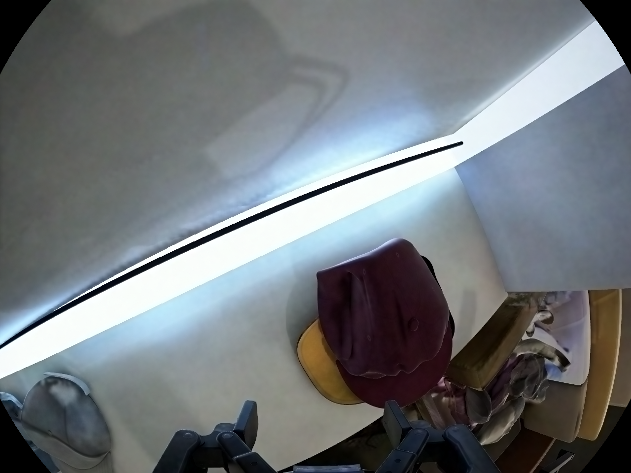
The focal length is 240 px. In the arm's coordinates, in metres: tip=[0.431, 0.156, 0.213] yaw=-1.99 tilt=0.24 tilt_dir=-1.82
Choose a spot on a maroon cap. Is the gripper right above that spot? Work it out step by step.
Maroon cap: at (398, 316)
Spot straight below the gripper: (287, 344)
Gap right in the picture ≈ 0.074 m
Gap up in the picture ≈ 0.062 m
Picture right, in the arm's axes = (cos(yaw), sin(yaw)) = (cos(-1.99), sin(-1.99)) = (-0.407, -0.913)
Picture up, in the arm's axes = (-sin(yaw), cos(yaw)) = (0.913, -0.407)
Move = gap right × picture right + gap up × picture up = 0.074 × (-0.407, -0.913) + 0.062 × (0.913, -0.407) = (0.026, -0.093) m
Goal = tip + move = (0.431, 0.156) + (0.026, -0.093) = (0.457, 0.063) m
Distance to move = √(0.026² + (-0.093)²) = 0.097 m
Lined up (within 0.02 m)? 0.097 ≥ 0.02, so no
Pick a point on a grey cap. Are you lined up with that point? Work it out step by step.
Grey cap: at (86, 391)
Spot straight below the gripper: (287, 344)
Gap right in the picture ≈ -0.345 m
Gap up in the picture ≈ -0.113 m
Picture right, in the arm's axes = (cos(yaw), sin(yaw)) = (cos(-1.99), sin(-1.99)) = (-0.407, -0.913)
Picture up, in the arm's axes = (-sin(yaw), cos(yaw)) = (0.913, -0.407)
Move = gap right × picture right + gap up × picture up = -0.345 × (-0.407, -0.913) + (-0.113) × (0.913, -0.407) = (0.037, 0.361) m
Goal = tip + move = (0.431, 0.156) + (0.037, 0.361) = (0.468, 0.517) m
Distance to move = √(0.037² + 0.361²) = 0.363 m
Lined up (within 0.02 m)? 0.363 ≥ 0.02, so no
